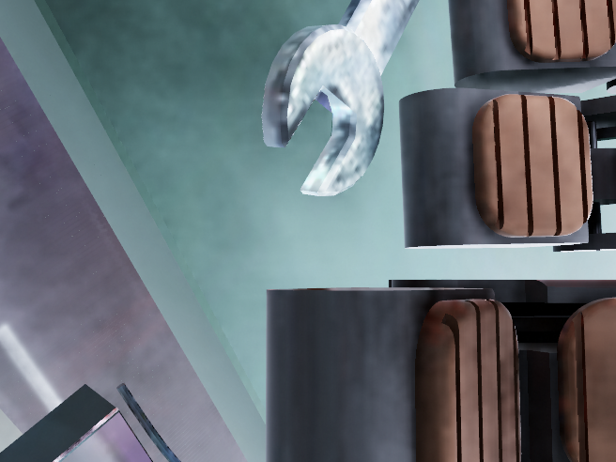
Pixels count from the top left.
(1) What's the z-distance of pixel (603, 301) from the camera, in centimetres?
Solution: 6.2 centimetres
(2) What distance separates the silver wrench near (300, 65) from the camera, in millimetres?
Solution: 76 millimetres
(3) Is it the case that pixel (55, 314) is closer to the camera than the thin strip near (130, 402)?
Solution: No
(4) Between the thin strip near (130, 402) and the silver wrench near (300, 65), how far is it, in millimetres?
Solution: 153 millimetres
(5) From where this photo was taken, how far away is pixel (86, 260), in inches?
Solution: 36.6 inches
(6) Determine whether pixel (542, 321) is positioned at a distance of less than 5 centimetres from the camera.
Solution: No
